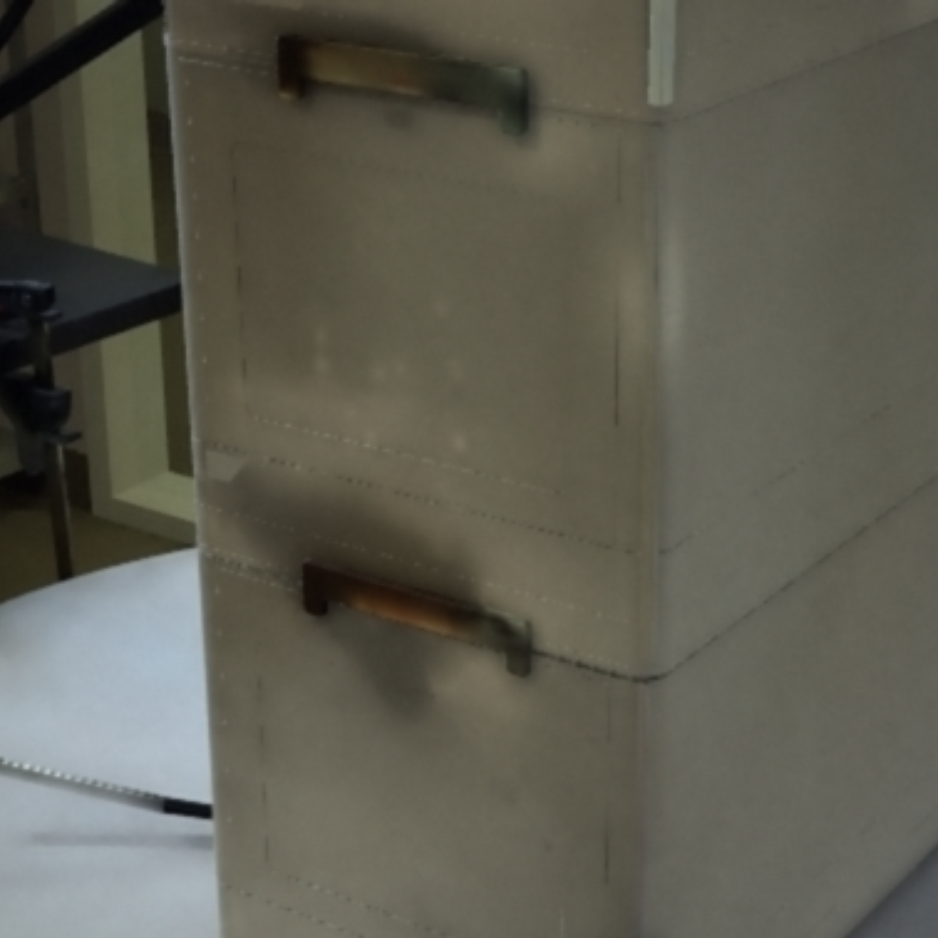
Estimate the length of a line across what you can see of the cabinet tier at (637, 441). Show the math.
True span ≈ 26.2 cm
Edge pixels: (623, 121), (648, 676)
Apparent span = √((648 - 623)² + (676 - 121)²) = 556 px
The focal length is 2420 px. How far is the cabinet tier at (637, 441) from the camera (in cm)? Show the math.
Depth = focal length · true span / apparent span = 2420 · 26.2 / 556 = 114.0 cm
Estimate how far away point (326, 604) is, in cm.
123.5
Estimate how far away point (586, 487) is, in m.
1.12
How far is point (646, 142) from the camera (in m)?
1.04
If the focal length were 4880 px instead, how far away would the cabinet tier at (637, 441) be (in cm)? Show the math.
Depth = focal length · true span / apparent span = 4880 · 26.2 / 556 = 230.0 cm
